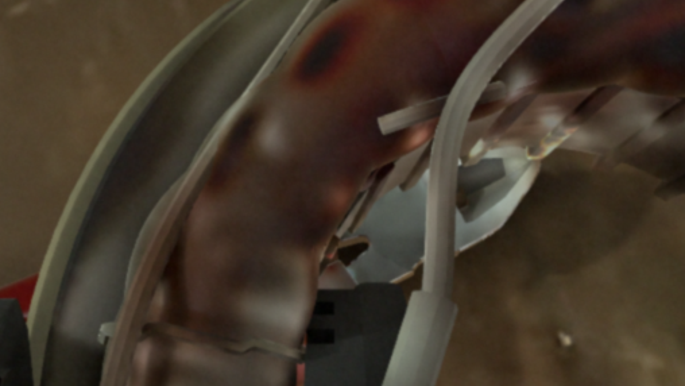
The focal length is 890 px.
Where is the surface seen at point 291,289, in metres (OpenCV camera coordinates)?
(-0.003, 0.007, 0.061)

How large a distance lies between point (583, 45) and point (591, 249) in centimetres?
15.6

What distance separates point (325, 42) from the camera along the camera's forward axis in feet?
0.209

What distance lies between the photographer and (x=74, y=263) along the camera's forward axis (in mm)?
69

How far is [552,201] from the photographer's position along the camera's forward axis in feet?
0.709

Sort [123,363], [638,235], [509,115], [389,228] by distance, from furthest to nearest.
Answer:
[638,235]
[389,228]
[509,115]
[123,363]

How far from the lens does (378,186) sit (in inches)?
2.77

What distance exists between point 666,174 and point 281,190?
0.048 meters

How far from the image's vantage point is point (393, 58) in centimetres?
6.3

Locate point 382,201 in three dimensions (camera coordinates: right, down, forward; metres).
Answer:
(0.009, 0.002, 0.195)

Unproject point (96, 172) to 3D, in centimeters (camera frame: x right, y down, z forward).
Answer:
(-2.4, -0.2, 8.7)

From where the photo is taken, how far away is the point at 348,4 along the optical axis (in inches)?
2.58

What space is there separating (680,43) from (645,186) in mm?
159

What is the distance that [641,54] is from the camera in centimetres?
6.7

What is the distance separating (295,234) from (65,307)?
0.066ft

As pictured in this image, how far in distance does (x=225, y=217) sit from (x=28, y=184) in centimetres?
17.3

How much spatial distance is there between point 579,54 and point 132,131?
35mm

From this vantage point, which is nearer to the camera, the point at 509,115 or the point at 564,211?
the point at 509,115

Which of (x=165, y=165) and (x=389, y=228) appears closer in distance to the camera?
(x=165, y=165)

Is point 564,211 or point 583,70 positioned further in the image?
point 564,211

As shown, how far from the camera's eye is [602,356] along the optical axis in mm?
208

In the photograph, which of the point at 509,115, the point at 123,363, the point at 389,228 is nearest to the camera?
the point at 123,363

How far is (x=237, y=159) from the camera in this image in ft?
0.199
